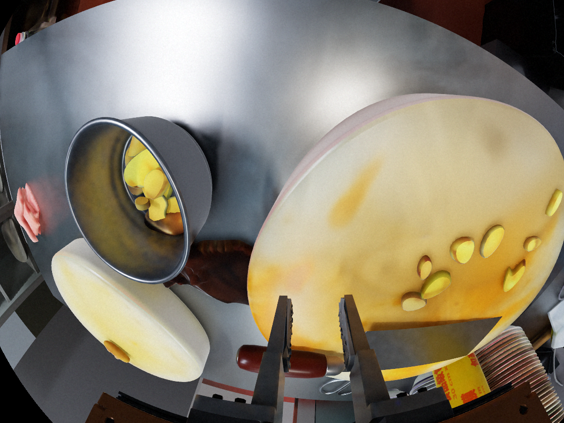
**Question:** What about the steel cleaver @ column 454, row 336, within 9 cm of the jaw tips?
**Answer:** No

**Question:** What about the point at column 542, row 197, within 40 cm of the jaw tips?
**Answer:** Yes

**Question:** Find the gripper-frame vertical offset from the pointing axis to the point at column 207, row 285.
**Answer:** 10.2 cm down

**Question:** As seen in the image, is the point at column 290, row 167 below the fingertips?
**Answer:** No

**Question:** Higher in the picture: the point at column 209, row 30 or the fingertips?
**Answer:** The point at column 209, row 30

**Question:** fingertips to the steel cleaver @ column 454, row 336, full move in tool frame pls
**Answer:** 17.0 cm to the right / 13.0 cm down / 4.3 cm forward

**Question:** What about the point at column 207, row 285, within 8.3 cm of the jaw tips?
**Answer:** No

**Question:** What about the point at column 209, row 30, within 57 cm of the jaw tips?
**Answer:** Yes

